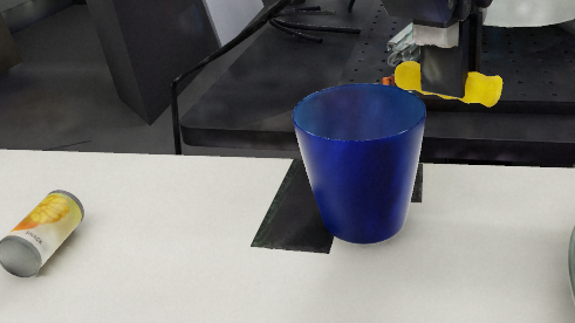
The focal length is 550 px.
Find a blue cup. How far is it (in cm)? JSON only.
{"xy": [355, 174], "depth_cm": 29.9}
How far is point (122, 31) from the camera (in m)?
2.017
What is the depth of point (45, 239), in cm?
33.2
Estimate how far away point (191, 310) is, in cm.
29.7
